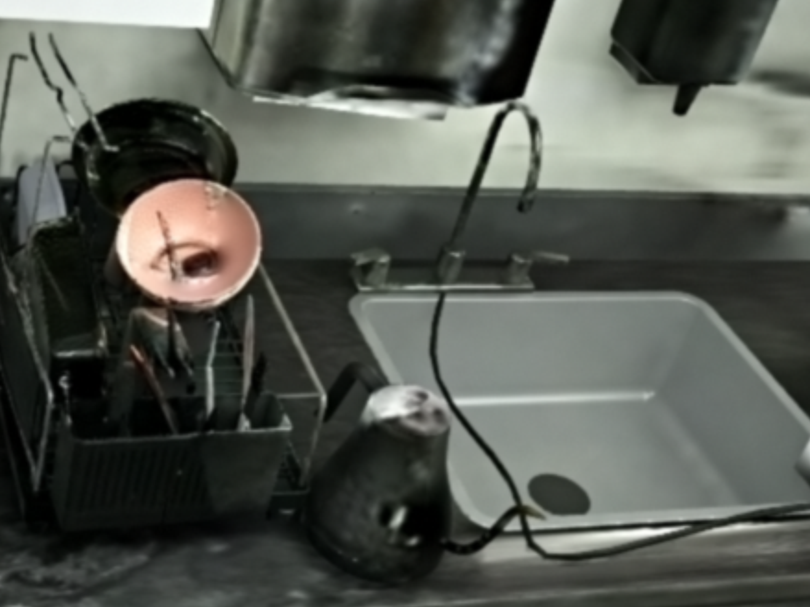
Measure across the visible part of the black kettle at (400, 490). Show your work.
Physical span ≈ 16.7 cm
Endpoints: (332, 564), (448, 440)
Apparent span = √((448 − 332)² + (564 − 440)²) = 170 px
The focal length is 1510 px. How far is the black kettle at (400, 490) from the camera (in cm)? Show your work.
Distance = focal length × physical span / apparent span = 1510 × 16.7 / 170 = 148.3 cm
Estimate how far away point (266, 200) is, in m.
1.858
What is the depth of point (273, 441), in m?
1.378
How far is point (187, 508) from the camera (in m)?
1.398
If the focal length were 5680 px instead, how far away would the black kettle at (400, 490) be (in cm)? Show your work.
Distance = focal length × physical span / apparent span = 5680 × 16.7 / 170 = 558.0 cm
